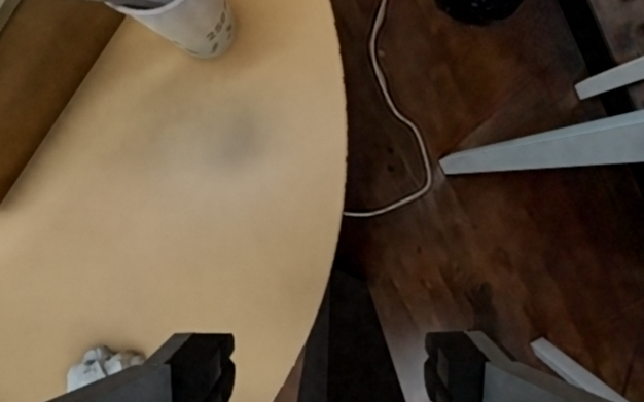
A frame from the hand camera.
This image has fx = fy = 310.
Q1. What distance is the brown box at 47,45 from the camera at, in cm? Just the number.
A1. 26.7

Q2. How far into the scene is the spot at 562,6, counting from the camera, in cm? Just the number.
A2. 98.0

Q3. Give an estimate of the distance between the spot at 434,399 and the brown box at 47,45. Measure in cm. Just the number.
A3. 34.9

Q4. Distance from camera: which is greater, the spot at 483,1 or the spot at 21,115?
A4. spot at 483,1

